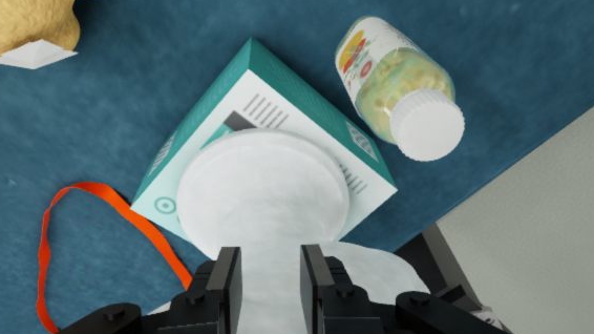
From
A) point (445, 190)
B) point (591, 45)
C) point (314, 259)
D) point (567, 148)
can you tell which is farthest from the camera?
point (567, 148)

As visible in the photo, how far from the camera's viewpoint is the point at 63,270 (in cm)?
50.9

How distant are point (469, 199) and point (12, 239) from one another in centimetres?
131.1

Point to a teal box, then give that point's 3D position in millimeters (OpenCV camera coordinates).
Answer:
(248, 80), at (-35, -63, 302)

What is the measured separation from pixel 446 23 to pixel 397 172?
0.542 ft

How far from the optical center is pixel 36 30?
286mm

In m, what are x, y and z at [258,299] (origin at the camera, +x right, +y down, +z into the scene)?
(-0.017, 0.060, 0.188)

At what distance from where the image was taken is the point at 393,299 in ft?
0.668

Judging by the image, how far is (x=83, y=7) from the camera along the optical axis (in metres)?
0.357

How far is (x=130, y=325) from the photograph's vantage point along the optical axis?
9.8 cm

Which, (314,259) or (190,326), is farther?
(314,259)

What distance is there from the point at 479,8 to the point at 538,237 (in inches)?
56.29

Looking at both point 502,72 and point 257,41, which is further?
point 502,72

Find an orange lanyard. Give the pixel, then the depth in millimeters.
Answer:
(125, 210), 463 millimeters

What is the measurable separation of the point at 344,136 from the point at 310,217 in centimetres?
9.9

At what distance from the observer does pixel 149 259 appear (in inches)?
20.06

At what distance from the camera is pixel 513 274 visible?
5.342 feet

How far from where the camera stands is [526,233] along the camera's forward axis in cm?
151.7

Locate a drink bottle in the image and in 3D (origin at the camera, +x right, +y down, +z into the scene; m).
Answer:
(402, 69), at (0.066, -0.061, 0.259)

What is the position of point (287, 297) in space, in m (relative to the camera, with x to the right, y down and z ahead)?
(-0.004, 0.059, 0.188)
